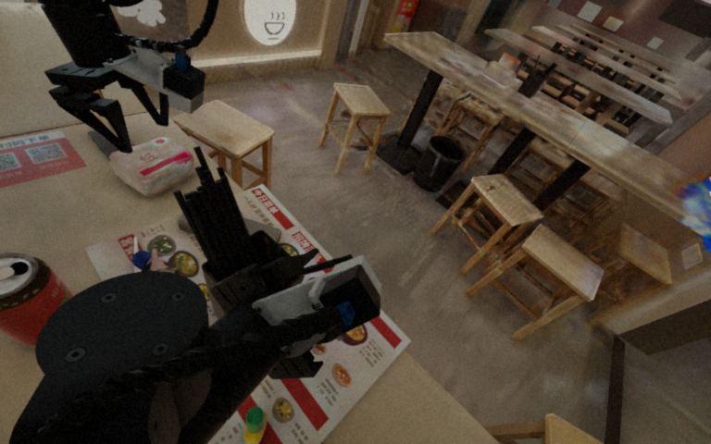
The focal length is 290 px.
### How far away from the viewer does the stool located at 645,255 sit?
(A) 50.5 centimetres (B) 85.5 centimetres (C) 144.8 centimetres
C

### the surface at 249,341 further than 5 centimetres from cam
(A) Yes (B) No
A

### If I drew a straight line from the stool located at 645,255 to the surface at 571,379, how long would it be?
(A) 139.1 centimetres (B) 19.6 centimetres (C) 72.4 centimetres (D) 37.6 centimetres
C

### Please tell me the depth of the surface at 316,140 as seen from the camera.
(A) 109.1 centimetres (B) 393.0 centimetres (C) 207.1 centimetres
C

